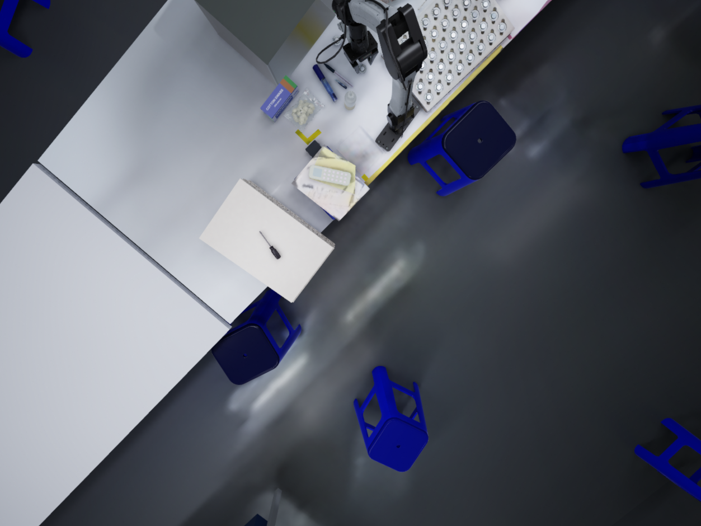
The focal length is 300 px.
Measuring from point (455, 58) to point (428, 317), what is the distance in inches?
59.52

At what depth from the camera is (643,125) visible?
75.13 inches

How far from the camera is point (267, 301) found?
182.8 cm

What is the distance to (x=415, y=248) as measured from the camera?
6.565 ft

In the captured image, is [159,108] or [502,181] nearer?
[159,108]

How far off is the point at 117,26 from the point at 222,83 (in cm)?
123.7

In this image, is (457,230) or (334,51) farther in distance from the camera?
(457,230)

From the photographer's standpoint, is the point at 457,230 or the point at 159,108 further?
the point at 457,230

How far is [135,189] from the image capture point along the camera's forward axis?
116.6cm

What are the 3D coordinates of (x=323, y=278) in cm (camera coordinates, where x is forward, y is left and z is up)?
(201.5, 18.2, -10.2)

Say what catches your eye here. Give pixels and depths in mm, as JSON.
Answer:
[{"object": "white tray", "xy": [479, 59], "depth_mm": 1095}, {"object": "blue stool", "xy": [500, 136], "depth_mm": 1440}]

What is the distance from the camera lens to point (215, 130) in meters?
1.137

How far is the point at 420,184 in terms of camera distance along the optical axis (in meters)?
1.926

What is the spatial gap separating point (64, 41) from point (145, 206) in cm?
142.2

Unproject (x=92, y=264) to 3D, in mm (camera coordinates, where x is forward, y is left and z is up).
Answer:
(1212, 1033, -5)

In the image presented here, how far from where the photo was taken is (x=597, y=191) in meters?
1.975

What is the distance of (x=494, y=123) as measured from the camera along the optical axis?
1428 millimetres

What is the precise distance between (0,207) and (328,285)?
1.519m
